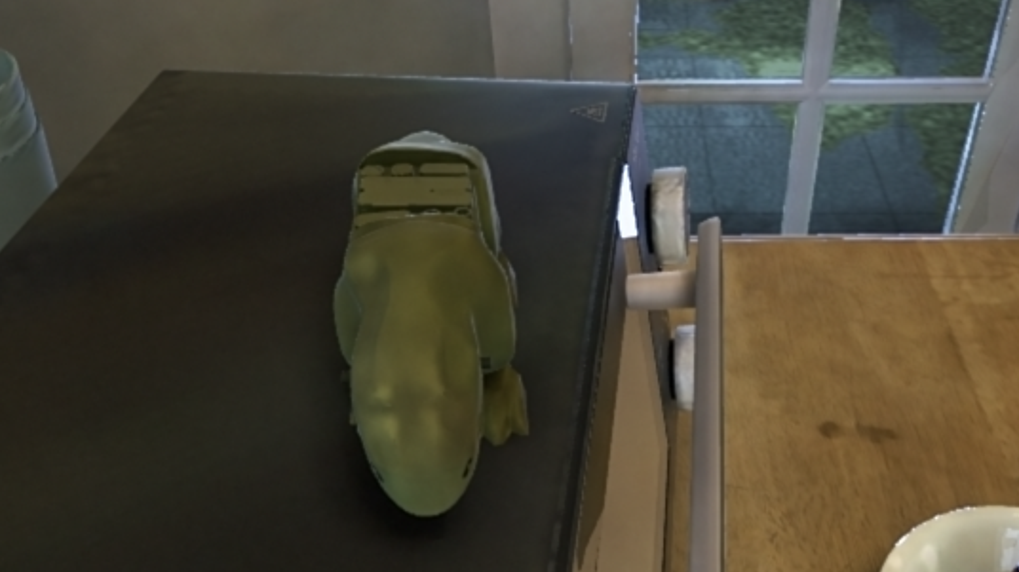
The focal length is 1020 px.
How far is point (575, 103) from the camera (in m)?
0.41
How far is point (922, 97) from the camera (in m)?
1.71
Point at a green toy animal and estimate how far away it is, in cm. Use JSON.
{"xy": [407, 308], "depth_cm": 23.5}
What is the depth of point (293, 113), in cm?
40.9
